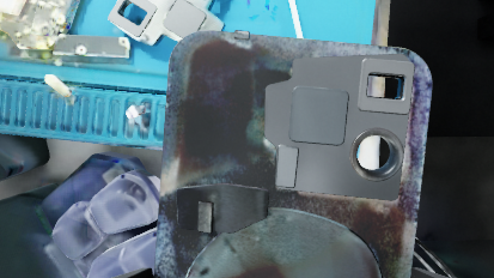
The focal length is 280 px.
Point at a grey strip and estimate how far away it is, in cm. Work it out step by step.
Location: (62, 48)
Edge pixels: (55, 44), (129, 47)
Size in the image = sqrt((129 - 55)^2 + (47 - 44)^2) = 74 px
Actual size ≈ 3.1 cm
Depth = focal length * actual size / size in the image = 280 * 3.1 / 74 = 11.7 cm
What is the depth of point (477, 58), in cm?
66.8
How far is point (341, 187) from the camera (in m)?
0.081
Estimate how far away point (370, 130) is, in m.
0.080
